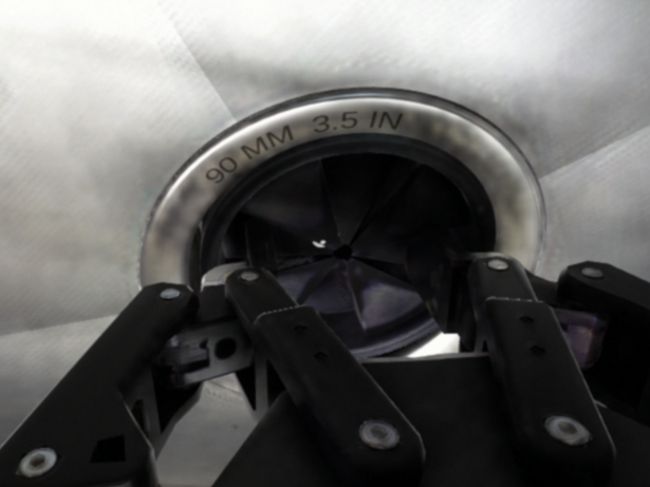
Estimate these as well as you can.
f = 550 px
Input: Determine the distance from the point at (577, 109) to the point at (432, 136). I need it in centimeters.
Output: 3.4 cm
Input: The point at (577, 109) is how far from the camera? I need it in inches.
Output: 5.5 in
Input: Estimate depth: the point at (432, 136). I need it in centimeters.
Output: 13.8 cm
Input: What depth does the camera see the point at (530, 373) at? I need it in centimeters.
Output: 9.1 cm
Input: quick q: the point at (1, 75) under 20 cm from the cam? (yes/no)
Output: Yes
